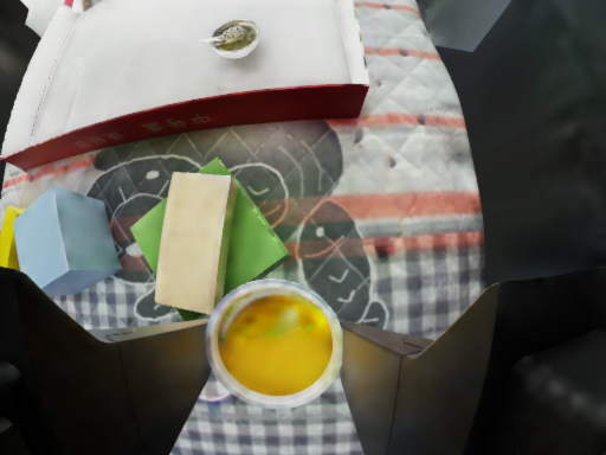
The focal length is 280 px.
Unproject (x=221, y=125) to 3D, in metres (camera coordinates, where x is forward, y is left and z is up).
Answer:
(0.192, 0.060, 0.076)

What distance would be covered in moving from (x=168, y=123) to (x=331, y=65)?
13.4 centimetres

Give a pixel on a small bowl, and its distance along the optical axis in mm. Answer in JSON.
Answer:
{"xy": [288, 343], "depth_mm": 81}

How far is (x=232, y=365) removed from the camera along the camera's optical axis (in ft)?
0.260

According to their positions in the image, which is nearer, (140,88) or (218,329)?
(218,329)

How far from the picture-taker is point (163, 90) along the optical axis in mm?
198

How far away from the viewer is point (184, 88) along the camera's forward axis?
19.8 cm

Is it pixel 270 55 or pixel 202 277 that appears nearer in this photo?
pixel 202 277

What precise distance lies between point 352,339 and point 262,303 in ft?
0.097

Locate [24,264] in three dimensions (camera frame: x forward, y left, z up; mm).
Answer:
(127, 197, -26)

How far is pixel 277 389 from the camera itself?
7.9 centimetres

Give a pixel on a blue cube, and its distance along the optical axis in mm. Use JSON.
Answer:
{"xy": [47, 247], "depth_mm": 128}

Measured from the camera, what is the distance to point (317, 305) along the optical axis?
0.078m

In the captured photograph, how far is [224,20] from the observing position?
0.207m

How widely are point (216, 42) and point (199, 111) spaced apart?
7.6 centimetres

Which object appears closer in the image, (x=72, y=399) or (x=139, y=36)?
(x=72, y=399)

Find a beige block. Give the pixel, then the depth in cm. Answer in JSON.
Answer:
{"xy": [199, 223], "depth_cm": 11.6}

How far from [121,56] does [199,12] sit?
9.1 cm

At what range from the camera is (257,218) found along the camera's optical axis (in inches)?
5.05

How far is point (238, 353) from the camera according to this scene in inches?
3.16
